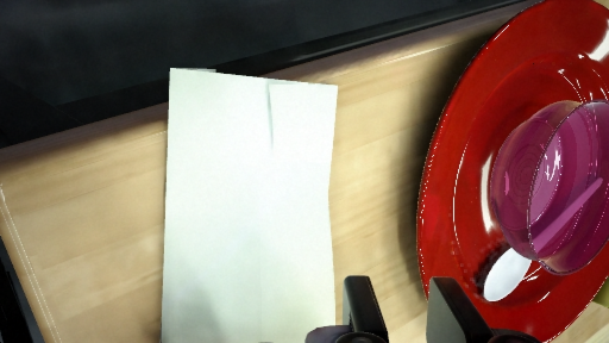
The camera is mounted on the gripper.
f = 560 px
Question: State the lateral offset of the white spoon with respect to the gripper tips.
1. 12.2 cm to the right
2. 12.2 cm to the left
Answer: 1

Question: State the lateral offset of point 418,100 with respect to the gripper tips.
1. 4.6 cm to the right
2. 4.6 cm to the left
Answer: 1

Question: State the lateral offset of the white napkin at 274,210 with respect to the gripper tips.
1. 3.9 cm to the left
2. 3.9 cm to the right
Answer: 1

